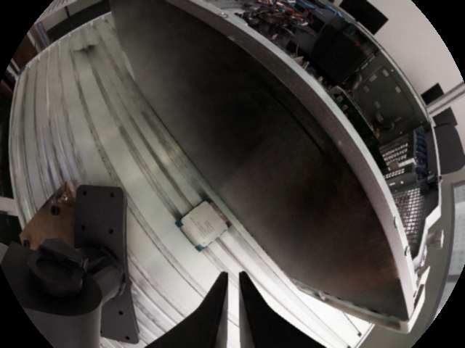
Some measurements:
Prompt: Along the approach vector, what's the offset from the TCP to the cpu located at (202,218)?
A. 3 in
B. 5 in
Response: B

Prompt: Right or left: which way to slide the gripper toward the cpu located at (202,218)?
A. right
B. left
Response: B

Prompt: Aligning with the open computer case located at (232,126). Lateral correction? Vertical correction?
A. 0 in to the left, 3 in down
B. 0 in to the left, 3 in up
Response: B

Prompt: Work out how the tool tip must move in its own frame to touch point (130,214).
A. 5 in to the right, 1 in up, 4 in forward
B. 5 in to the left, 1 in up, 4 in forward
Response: B

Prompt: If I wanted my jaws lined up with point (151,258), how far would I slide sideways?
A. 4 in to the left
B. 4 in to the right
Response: A

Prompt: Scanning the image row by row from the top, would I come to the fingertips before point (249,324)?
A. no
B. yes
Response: B

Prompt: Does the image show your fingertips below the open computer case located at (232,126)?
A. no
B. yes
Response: B

